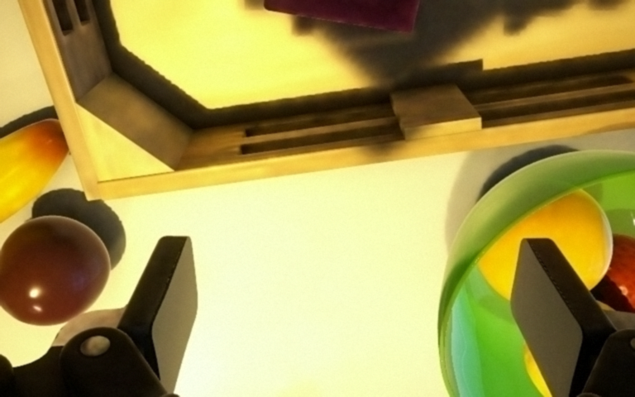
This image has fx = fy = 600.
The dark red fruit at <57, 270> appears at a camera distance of 27.3 centimeters.
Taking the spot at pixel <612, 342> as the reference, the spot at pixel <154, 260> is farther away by 2.7 centimeters.
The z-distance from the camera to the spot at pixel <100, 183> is 24.5 centimeters.
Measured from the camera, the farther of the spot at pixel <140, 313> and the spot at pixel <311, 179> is the spot at pixel <311, 179>.
